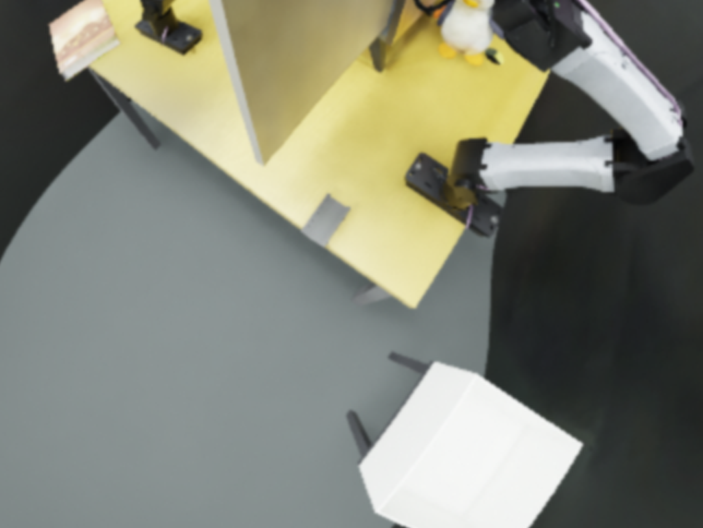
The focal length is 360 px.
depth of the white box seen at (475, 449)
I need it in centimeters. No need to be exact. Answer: About 82 cm.
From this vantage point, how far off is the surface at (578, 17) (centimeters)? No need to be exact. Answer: Around 22 cm.
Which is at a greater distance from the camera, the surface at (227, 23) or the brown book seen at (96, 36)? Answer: The brown book seen at (96, 36) is the more distant one.
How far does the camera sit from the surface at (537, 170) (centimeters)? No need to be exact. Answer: 43 cm.
